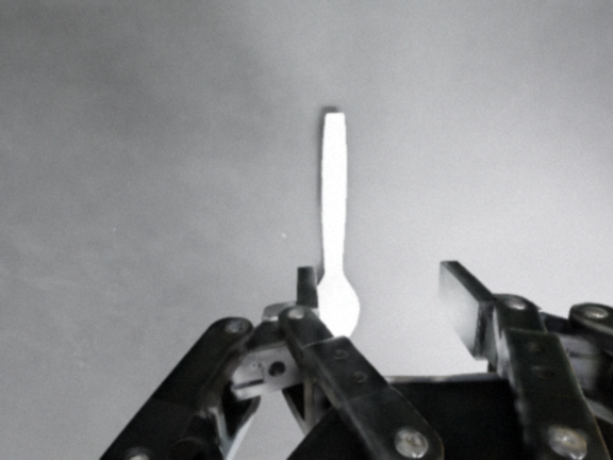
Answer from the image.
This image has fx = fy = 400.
Depth order question: does the white spoon at (342,299) come after the point at (131,48) going away from the camera? yes
Now determine: the point at (507,128) or the point at (595,437), which is farther from the camera? Answer in a sentence. Of the point at (507,128) and the point at (595,437), the one with the larger depth is the point at (507,128).
Tell me the distance from the viewpoint to the point at (257,179). Answer in a sentence. From the lens, the point at (257,179) is about 21.5 cm away.
What is the depth value of the point at (359,261)? Answer in a sentence. The z-distance from the camera to the point at (359,261) is 23.8 cm.
The point at (543,357) from the white spoon at (342,299), distance? Answer in a sentence. The Euclidean distance from the point at (543,357) to the white spoon at (342,299) measures 14.7 cm.
From where this photo was taken, how far away is the point at (444,277)? Answer in a sentence. The camera sees the point at (444,277) at a depth of 16.0 cm.
What's the range from the camera to the point at (543,357)? Answer in a sentence. Looking through the camera, the point at (543,357) is about 9.0 cm away.
